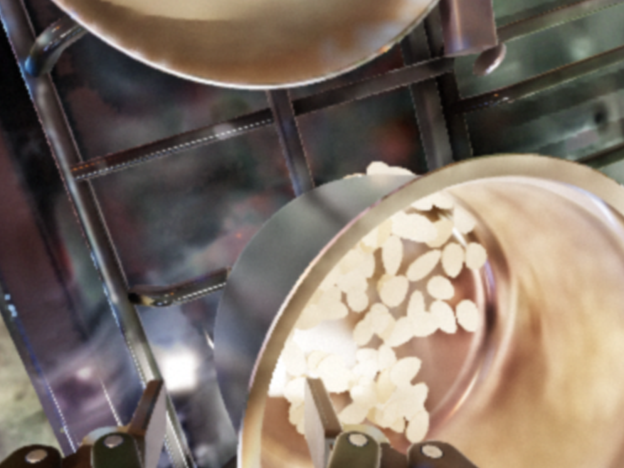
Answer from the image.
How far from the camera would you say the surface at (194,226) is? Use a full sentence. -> Relative to the camera, the surface at (194,226) sits at a depth of 28.2 centimetres.
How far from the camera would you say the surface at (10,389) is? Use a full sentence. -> Relative to the camera, the surface at (10,389) sits at a depth of 24.8 centimetres.
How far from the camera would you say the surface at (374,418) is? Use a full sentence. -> Relative to the camera, the surface at (374,418) sits at a depth of 27.4 centimetres.
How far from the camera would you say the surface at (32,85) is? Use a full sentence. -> Relative to the camera, the surface at (32,85) sits at a depth of 20.7 centimetres.
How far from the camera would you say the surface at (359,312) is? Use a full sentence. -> Relative to the camera, the surface at (359,312) sits at a depth of 26.2 centimetres.
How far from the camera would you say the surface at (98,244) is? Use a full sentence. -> Relative to the camera, the surface at (98,244) sits at a depth of 22.9 centimetres.
